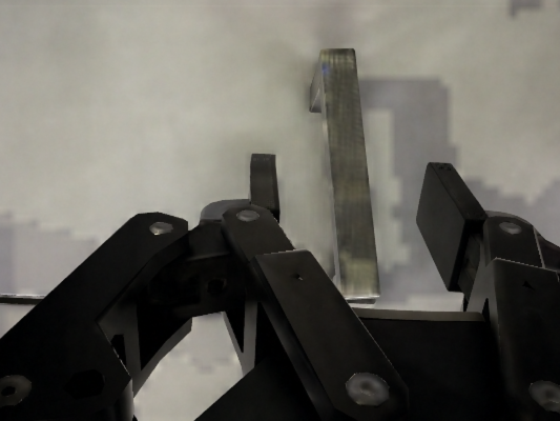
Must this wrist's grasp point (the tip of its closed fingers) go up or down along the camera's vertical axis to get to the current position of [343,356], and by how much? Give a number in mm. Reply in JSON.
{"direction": "down", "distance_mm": 28}

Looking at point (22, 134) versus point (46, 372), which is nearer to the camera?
point (46, 372)

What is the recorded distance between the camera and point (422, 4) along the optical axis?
0.775ft

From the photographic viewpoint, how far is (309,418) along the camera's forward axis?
0.250ft

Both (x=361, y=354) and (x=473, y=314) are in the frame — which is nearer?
(x=361, y=354)

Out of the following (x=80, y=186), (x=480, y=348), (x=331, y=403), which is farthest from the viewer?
(x=80, y=186)

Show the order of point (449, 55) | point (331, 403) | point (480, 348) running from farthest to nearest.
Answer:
point (449, 55) → point (480, 348) → point (331, 403)

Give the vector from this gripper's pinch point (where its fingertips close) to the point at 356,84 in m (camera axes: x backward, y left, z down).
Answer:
(-0.019, -0.006, -0.036)

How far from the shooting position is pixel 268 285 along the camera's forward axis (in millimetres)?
93

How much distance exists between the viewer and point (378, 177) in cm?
21.7

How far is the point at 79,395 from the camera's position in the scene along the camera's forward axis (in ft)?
0.263

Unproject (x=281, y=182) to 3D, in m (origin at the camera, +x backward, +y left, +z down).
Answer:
(-0.214, 0.000, -0.011)

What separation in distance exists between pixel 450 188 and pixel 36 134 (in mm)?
156

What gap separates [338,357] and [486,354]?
29 millimetres

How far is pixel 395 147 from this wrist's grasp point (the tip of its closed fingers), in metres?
0.058

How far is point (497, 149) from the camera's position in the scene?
8.75 inches

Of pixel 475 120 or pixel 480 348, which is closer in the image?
pixel 480 348

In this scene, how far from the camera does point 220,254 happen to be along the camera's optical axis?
118 mm

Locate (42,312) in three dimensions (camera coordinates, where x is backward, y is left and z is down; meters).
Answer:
(-0.089, 0.038, 0.016)

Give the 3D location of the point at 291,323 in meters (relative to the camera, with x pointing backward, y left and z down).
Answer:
(-0.084, -0.002, 0.017)

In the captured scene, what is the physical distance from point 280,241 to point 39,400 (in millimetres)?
54

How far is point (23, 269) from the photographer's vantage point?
0.201 m

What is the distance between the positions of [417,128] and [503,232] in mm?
106

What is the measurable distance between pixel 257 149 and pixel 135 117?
1.97 inches

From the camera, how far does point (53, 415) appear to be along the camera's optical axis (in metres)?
0.072

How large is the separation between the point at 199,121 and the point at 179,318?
0.374 feet

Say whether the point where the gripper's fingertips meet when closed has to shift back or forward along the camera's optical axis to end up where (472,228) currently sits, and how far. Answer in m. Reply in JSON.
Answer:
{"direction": "back", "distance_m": 0.038}
